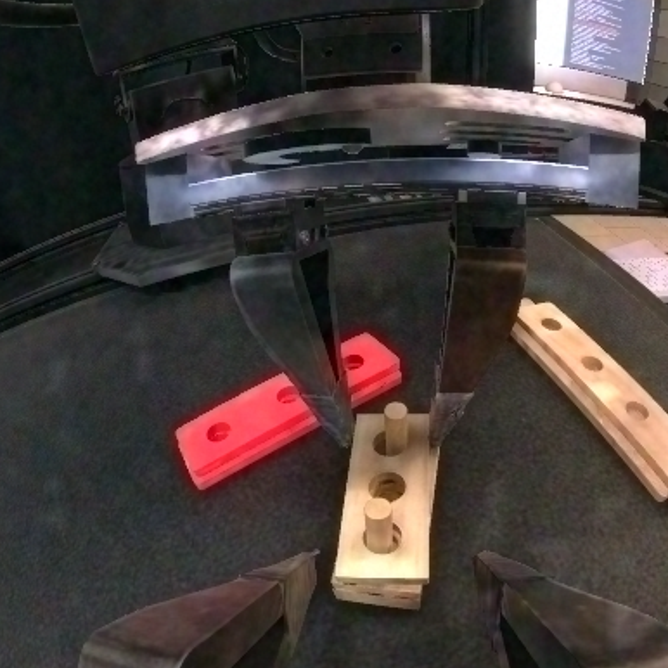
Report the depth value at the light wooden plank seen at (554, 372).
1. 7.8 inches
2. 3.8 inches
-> 1
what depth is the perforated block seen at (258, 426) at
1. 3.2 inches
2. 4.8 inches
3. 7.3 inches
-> 3
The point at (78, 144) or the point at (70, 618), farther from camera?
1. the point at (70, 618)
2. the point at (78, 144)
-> 2
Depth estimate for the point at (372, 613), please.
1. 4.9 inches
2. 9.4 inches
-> 1
